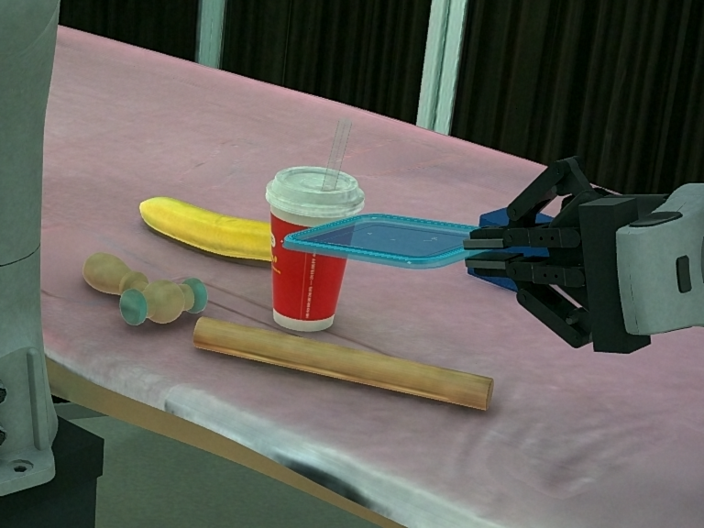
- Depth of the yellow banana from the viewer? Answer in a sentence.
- The yellow banana lies at roughly 146 cm from the camera.
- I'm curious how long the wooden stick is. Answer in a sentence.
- Measured end to end, the wooden stick is approximately 25 cm.
